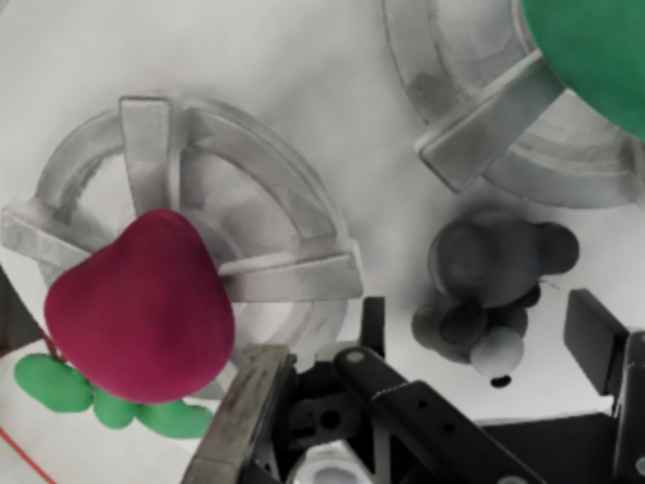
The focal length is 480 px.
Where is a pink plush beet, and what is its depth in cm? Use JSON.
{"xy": [165, 340], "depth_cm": 12.3}
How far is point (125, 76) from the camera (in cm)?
13.5
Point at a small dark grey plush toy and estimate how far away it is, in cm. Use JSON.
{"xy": [490, 266], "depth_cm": 13.1}
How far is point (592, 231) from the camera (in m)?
0.167
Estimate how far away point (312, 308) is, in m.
0.172
